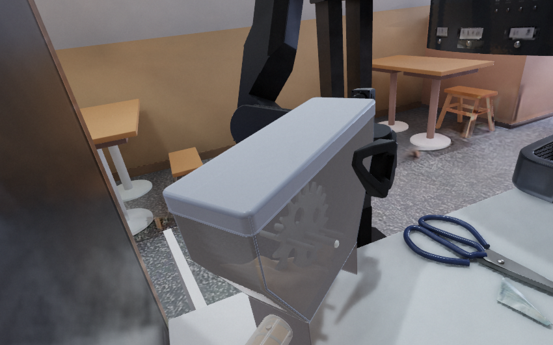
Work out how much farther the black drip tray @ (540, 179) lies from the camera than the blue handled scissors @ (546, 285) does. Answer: approx. 146 millimeters
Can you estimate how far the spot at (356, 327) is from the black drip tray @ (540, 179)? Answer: approx. 405 millimeters
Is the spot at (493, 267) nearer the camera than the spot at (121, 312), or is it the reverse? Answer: the spot at (121, 312)
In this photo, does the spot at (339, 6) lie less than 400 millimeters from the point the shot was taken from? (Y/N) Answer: N
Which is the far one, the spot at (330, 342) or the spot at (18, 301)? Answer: the spot at (330, 342)
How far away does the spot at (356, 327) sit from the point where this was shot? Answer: approx. 329 millimeters
